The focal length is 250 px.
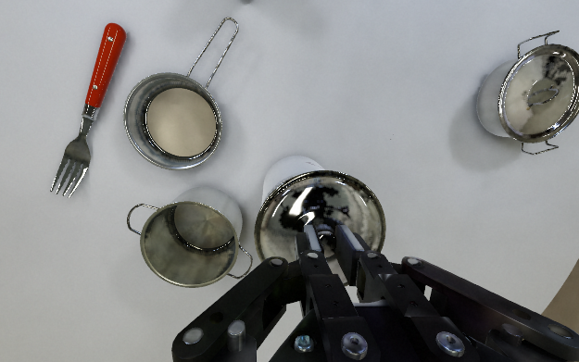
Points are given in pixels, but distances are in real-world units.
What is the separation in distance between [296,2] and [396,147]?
199 millimetres

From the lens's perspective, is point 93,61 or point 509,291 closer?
point 93,61

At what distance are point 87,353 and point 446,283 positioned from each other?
1.551ft

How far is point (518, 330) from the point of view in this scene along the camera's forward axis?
8.3cm

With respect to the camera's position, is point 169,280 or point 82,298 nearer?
point 169,280

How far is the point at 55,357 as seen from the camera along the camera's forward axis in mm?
345

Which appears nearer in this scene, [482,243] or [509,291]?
[482,243]

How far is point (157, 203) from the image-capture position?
302mm

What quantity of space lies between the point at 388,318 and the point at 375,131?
25.2cm

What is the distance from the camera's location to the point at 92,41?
0.255 m

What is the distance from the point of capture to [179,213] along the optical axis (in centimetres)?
30.7

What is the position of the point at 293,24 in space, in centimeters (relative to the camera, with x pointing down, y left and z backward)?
(-16.8, -0.4, -26.6)

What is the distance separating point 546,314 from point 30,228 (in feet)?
5.675

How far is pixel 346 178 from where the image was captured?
168 millimetres

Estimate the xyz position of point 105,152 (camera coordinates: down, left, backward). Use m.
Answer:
(-0.033, 0.211, -0.283)

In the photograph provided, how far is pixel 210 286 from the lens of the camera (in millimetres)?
337

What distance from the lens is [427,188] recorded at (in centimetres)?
32.6
